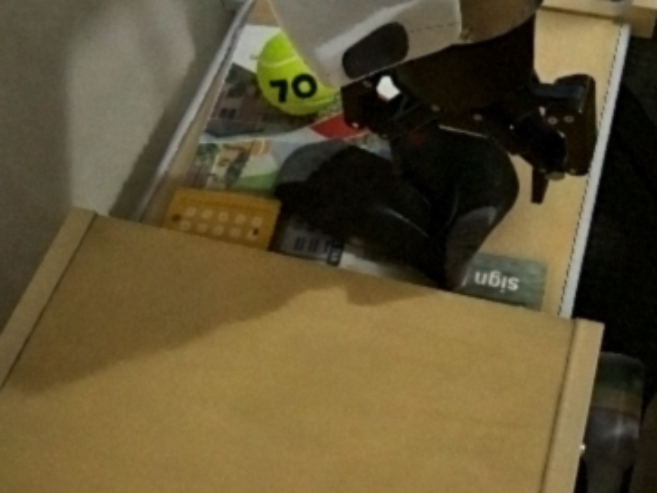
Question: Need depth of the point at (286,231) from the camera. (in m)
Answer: 0.63

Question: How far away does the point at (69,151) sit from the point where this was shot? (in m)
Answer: 0.74

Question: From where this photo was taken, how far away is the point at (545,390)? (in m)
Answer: 0.50

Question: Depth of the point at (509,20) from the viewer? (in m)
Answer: 0.35

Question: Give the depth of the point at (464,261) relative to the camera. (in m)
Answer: 0.54

